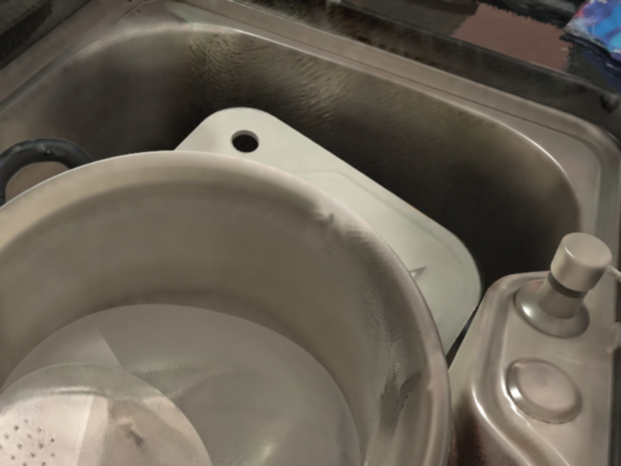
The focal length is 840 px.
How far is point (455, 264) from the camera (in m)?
0.612
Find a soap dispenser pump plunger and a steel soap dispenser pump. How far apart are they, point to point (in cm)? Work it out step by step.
Soap dispenser pump plunger: pixel (581, 273), depth ≈ 43.5 cm
Steel soap dispenser pump: pixel (541, 298), depth ≈ 46.2 cm
Offset in the image plane ≈ 2.0 cm
Depth offset = 46.2 − 43.5 = 2.7 cm
Total distance = √(offset in the image plane² + depth offset²) = √(2.0² + 2.7²) = 3.4 cm
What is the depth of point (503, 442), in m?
0.406
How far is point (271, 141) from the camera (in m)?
0.643
